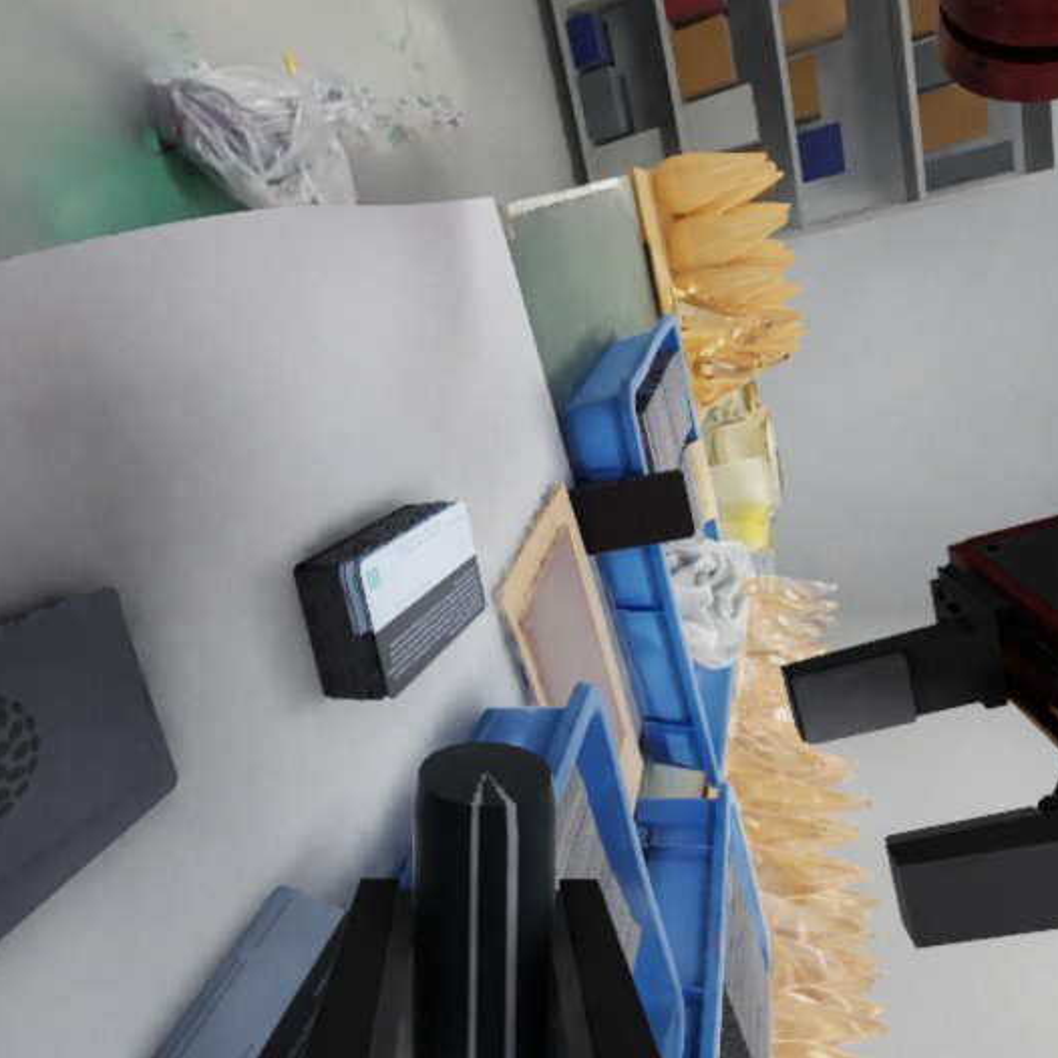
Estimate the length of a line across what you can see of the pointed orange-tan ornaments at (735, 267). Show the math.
Real size ≈ 33.0 cm
Edges: (713, 153), (758, 377)
Size in pixels = √((758 − 713)² + (377 − 153)²) = 228 px
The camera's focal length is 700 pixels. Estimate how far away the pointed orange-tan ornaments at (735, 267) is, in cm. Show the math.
Distance = focal length × real size / size in pixels = 700 × 33.0 / 228 = 101.3 cm
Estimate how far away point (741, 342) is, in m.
0.966
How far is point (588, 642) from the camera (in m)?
0.505
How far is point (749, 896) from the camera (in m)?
0.607
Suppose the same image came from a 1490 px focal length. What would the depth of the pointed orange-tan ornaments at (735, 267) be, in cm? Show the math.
Distance = focal length × real size / size in pixels = 1490 × 33.0 / 228 = 215.7 cm
